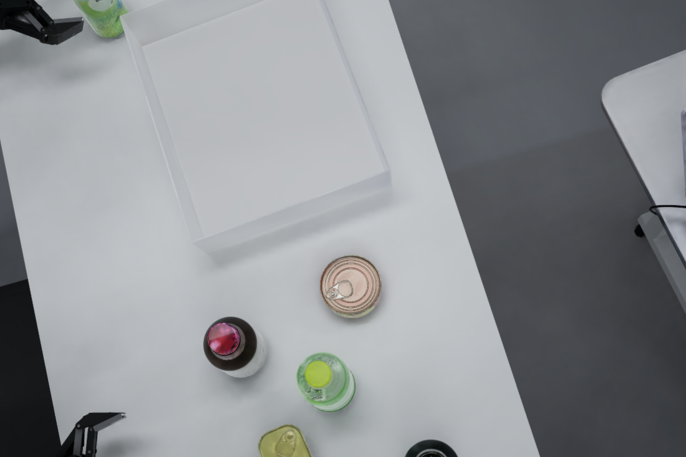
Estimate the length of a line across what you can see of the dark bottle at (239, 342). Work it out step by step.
Physical size: about 6.6 cm
Edges: (215, 367), (254, 327)
Apparent size = sqrt((254 - 215)^2 + (367 - 327)^2) = 56 px
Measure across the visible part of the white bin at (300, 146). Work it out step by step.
Physical size: about 27.9 cm
Edges: (158, 139), (350, 66)
Apparent size = sqrt((350 - 158)^2 + (139 - 66)^2) = 205 px
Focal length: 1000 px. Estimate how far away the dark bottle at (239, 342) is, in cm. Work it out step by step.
Distance from the camera = focal length * physical size / apparent size = 1000 * 6.6 / 56 = 117.9 cm
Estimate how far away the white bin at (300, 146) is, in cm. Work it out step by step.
Distance from the camera = focal length * physical size / apparent size = 1000 * 27.9 / 205 = 136.1 cm
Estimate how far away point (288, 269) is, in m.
1.308
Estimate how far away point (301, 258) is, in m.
1.309
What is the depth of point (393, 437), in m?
1.237
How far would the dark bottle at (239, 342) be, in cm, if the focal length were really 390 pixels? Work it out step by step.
Distance from the camera = focal length * physical size / apparent size = 390 * 6.6 / 56 = 46.0 cm
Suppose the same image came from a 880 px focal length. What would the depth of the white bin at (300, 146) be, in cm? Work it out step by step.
Distance from the camera = focal length * physical size / apparent size = 880 * 27.9 / 205 = 119.8 cm
